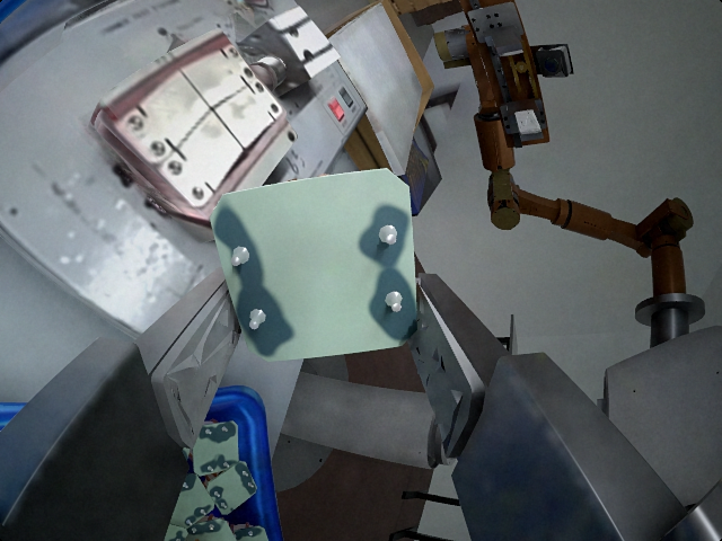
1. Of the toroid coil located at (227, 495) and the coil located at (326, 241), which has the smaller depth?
coil
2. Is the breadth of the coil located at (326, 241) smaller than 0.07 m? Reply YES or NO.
YES
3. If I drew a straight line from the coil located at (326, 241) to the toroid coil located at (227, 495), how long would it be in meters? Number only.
0.210
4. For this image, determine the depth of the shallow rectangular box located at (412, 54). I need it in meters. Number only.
0.444
